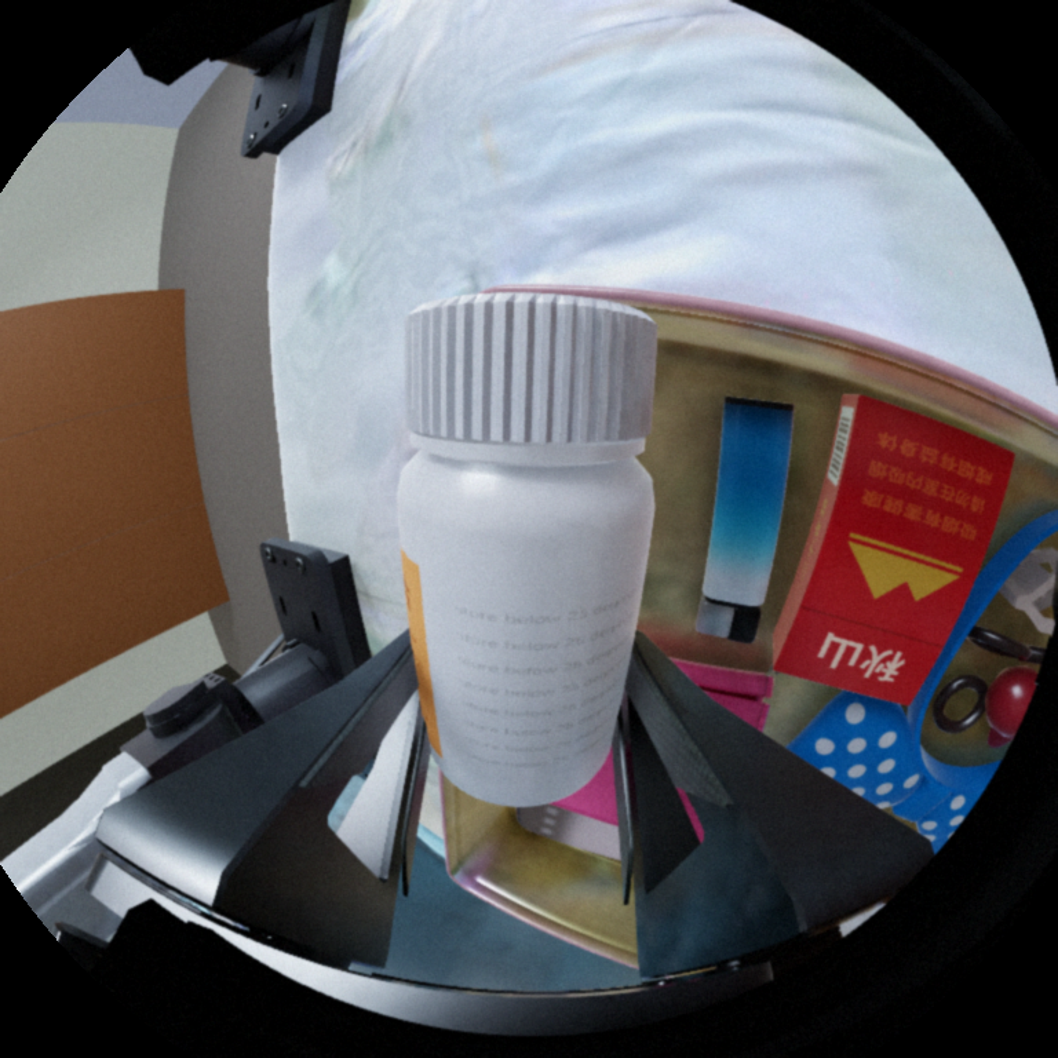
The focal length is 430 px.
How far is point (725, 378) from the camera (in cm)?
12.0
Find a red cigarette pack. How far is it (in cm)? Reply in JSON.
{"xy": [937, 525], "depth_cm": 8.0}
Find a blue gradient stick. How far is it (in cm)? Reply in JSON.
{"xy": [729, 590], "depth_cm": 12.7}
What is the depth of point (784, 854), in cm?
3.0
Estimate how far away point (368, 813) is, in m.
0.07
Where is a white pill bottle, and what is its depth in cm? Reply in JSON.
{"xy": [539, 650], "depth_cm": 6.5}
